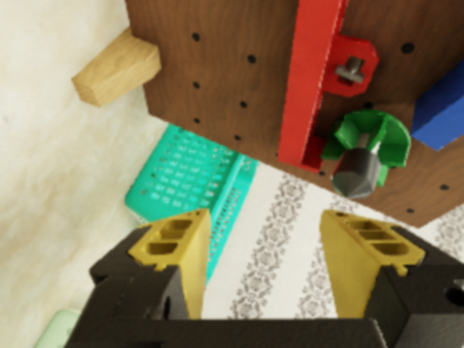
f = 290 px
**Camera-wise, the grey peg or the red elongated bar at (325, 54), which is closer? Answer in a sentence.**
In the depth comparison of the grey peg and the red elongated bar at (325, 54), the closer one is the red elongated bar.

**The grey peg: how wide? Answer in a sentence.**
Measured across, the grey peg comes to 25 mm.

